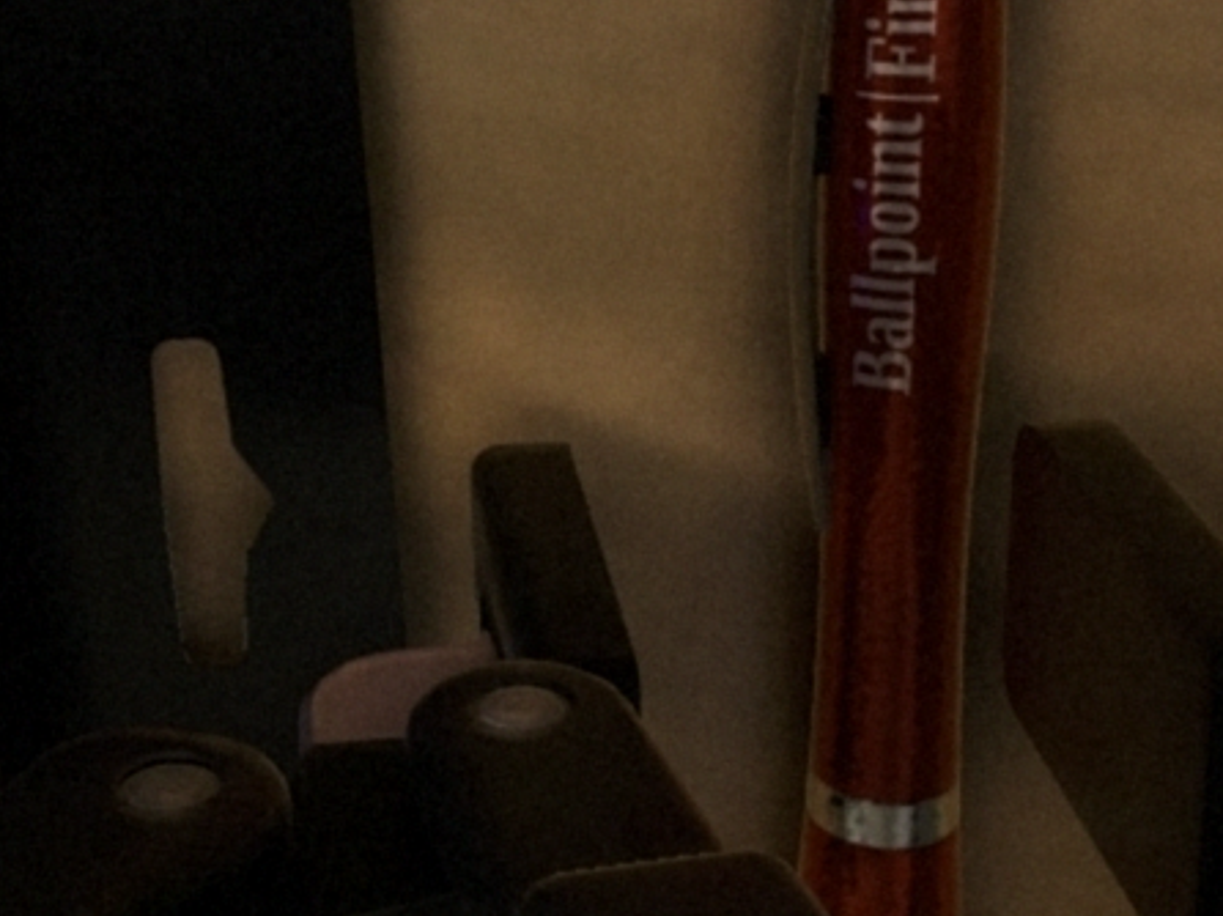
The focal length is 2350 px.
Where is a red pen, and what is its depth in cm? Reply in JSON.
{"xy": [878, 399], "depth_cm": 16.9}
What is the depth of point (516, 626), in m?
0.137
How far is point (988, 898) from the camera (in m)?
0.197
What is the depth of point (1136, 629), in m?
0.141
